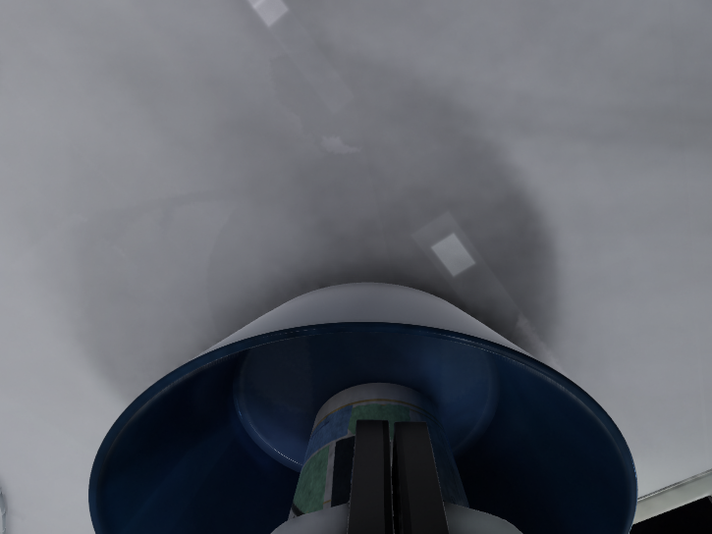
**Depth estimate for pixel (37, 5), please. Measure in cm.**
14.9

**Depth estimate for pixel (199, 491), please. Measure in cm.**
20.7

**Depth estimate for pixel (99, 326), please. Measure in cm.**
20.9

